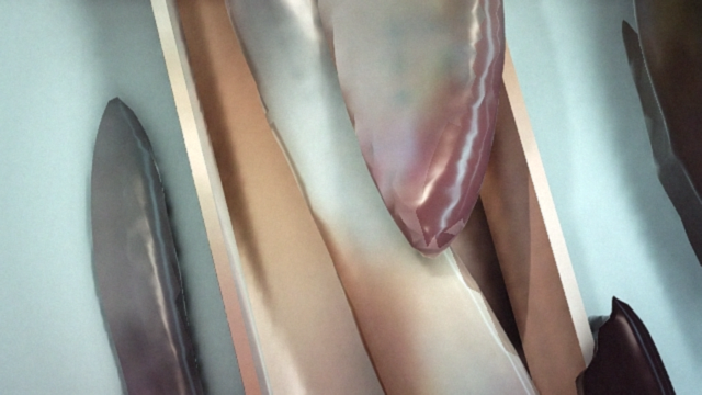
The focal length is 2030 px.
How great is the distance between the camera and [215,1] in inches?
30.05

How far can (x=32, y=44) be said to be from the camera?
29.89 inches

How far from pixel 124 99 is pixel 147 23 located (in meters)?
0.031

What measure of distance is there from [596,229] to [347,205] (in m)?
0.115

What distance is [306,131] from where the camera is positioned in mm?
689

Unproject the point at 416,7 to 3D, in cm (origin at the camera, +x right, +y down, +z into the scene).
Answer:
(2.2, -6.3, 67.2)

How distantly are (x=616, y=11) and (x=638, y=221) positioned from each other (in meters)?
0.083

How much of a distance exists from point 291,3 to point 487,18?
0.071 meters

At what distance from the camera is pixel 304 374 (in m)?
0.725

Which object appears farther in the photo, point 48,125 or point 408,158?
point 48,125

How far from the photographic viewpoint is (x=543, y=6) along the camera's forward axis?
0.775 metres

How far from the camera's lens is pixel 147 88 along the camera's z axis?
757 mm

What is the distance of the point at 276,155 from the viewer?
0.748m

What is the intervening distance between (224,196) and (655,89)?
16.1 centimetres

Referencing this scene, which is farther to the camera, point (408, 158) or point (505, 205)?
point (505, 205)

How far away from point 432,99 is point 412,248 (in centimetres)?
5.1

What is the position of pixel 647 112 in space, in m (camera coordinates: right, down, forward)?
(0.110, -0.032, 0.754)

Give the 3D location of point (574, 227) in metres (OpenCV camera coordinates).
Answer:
(0.083, 0.011, 0.750)

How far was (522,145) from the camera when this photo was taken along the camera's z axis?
0.700 meters

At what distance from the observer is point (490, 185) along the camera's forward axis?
2.416 feet

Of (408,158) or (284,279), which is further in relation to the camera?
(284,279)
